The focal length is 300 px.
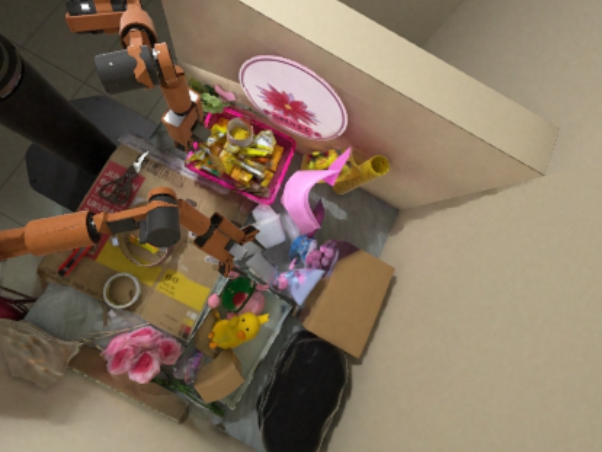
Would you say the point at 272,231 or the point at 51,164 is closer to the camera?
the point at 272,231

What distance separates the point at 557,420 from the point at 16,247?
77.6cm

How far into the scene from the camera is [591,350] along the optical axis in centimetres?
43.4

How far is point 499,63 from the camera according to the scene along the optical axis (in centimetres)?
95.5

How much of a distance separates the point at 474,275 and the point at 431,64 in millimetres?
412

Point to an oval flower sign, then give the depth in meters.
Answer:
(285,90), 0.664 meters

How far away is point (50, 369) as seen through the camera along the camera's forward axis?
0.629m

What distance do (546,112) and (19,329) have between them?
1.302m

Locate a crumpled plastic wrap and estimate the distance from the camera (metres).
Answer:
(31,356), 0.616 metres

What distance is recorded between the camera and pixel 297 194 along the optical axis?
2.505 feet

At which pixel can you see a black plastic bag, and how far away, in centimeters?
(291, 412), 72.4 centimeters

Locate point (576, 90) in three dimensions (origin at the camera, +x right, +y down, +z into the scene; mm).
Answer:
(516, -277, 642)

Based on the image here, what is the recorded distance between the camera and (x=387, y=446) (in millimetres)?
634

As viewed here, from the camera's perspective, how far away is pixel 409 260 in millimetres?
867

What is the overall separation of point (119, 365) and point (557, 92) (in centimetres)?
117.5

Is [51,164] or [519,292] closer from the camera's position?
[519,292]

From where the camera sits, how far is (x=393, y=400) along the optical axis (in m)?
0.677

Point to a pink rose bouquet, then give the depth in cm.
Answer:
(140, 359), 75.2 cm

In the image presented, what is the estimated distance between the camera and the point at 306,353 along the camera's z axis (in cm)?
76.0

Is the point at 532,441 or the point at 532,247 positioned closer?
the point at 532,441

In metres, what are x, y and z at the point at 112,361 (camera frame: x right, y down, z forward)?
(-0.503, 0.337, 0.740)
